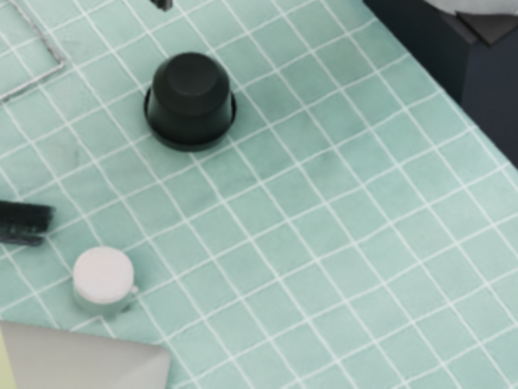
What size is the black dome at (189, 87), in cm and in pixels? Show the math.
Real size ≈ 8.4 cm
Edge pixels: (189, 52), (189, 144)
Size in the image = 144 - 52 = 92 px
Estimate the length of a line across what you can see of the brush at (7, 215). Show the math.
Real size ≈ 3.8 cm
Edge pixels: (4, 243), (9, 200)
Size in the image = √((9 - 4)² + (243 - 200)²) = 43 px
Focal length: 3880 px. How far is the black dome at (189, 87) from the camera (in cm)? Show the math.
Distance = focal length × real size / size in the image = 3880 × 8.4 / 92 = 354.3 cm
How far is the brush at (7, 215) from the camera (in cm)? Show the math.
Distance = focal length × real size / size in the image = 3880 × 3.8 / 43 = 342.9 cm
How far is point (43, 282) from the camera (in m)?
3.410
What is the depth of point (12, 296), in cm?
340.1
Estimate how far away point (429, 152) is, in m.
3.486
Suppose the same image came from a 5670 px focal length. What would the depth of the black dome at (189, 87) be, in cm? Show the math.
Distance = focal length × real size / size in the image = 5670 × 8.4 / 92 = 517.7 cm
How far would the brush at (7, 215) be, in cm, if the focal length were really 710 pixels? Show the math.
Distance = focal length × real size / size in the image = 710 × 3.8 / 43 = 62.7 cm
